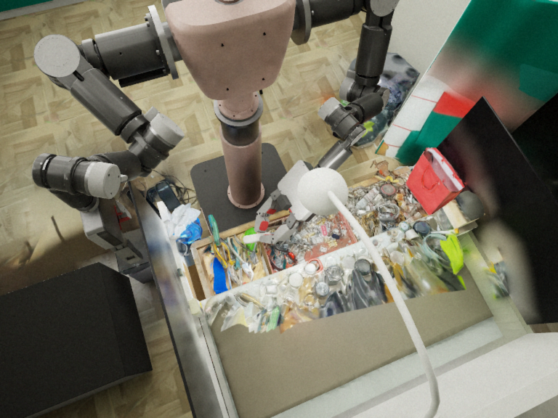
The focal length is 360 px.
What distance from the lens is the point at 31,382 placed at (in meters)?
1.42

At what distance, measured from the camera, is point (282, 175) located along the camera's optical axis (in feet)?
6.40

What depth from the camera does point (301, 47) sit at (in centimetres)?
257.6

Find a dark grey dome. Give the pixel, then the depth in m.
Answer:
(468, 202), 1.054 m

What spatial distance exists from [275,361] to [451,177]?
780mm

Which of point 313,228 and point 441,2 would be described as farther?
point 441,2

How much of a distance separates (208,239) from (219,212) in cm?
66.6

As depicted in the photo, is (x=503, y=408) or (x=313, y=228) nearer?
(x=503, y=408)

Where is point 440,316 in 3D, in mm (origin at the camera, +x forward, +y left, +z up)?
(1057, -469, -311)

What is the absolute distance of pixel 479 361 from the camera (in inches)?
39.24

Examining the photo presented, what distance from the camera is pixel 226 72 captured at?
0.92 m

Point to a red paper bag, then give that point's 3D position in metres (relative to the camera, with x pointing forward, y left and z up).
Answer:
[442,187], at (1.120, -0.503, 0.066)

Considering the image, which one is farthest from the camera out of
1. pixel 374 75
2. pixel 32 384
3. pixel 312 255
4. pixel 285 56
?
pixel 285 56

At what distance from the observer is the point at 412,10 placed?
2261 mm

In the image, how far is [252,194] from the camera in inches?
69.31

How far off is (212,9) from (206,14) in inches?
0.82

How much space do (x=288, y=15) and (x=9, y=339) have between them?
5.246 feet

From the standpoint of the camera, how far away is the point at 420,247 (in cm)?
112.4

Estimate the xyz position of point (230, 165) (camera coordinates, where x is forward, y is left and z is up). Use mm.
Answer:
(1487, 197, 176)
